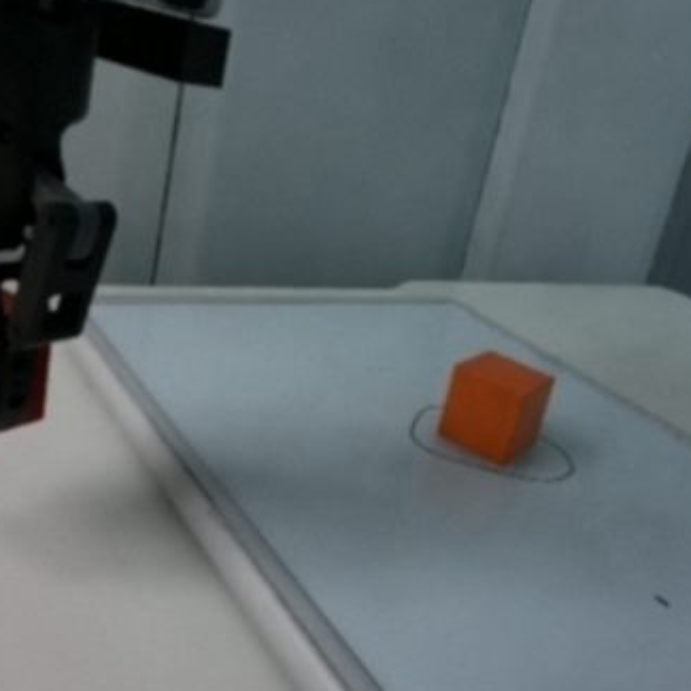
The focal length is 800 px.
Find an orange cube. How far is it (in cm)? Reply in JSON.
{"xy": [515, 405], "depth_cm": 48.0}
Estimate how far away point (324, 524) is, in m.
0.393
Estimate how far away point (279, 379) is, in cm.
54.2
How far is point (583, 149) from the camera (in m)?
1.076
